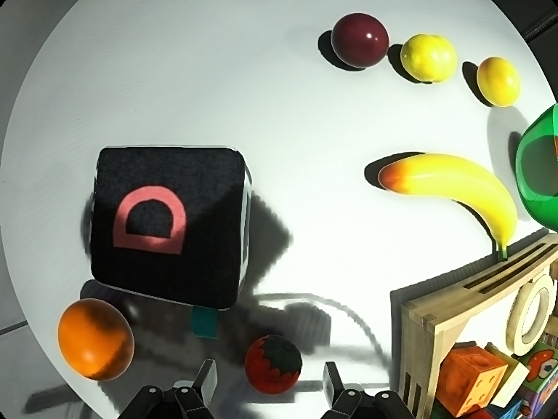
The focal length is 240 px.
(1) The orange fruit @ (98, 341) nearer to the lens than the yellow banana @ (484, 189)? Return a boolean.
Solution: true
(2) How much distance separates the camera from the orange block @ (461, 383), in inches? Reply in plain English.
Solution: It's about 5 in away.
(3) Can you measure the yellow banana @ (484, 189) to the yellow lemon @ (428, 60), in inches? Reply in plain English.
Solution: Approximately 5 in.
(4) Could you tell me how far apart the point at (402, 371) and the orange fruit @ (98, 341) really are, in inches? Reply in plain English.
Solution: It's about 10 in.
